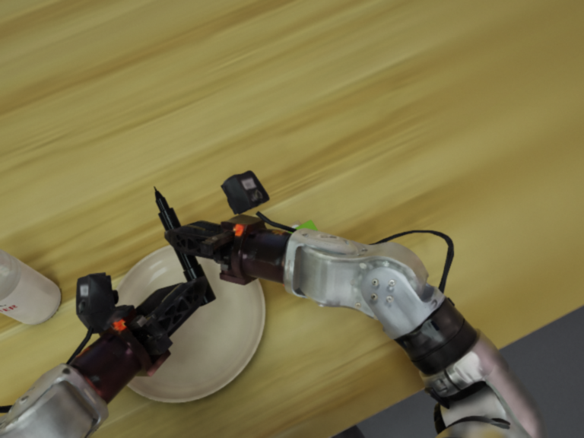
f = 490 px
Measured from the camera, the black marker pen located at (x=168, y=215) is 50 cm away.
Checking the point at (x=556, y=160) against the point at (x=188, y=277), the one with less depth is the point at (x=188, y=277).
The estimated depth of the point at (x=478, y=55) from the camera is 75 cm.
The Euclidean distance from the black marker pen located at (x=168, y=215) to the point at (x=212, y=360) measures 19 cm.
